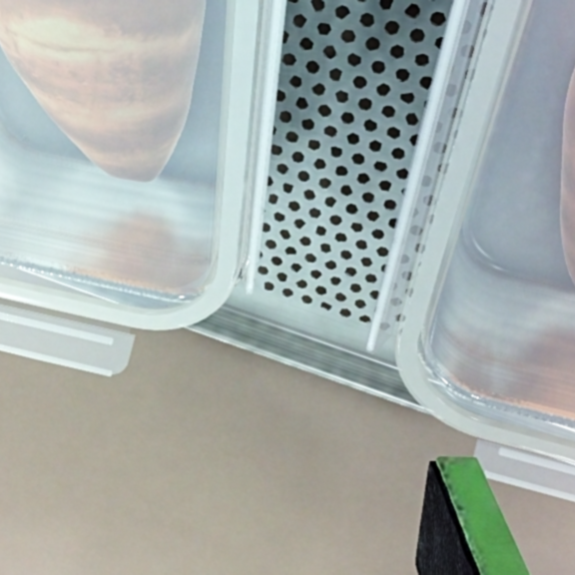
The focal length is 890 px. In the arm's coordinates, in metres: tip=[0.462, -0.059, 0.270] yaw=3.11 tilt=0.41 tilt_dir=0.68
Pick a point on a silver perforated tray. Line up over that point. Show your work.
Silver perforated tray: at (295, 336)
Where the gripper would land: (356, 46)
Error right in the picture ≈ -0.006 m
Error up in the picture ≈ -0.129 m
Picture right, in the arm's axes = (cos(yaw), sin(yaw)) = (cos(3.11), sin(3.11)) = (-1.000, 0.032)
Picture up, in the arm's axes = (-sin(yaw), cos(yaw)) = (-0.032, -1.000)
Move = error right * picture right + error up * picture up = -0.006 * (-1.000, 0.032) + (-0.129) * (-0.032, -1.000) = (0.010, 0.129) m
Target = tip + move = (0.462, -0.059) + (0.010, 0.129) = (0.472, 0.070) m
Distance to move = sqrt(0.010^2 + 0.129^2) = 0.129 m
Already lined up (within 0.02 m)? 0.129 >= 0.02, so no
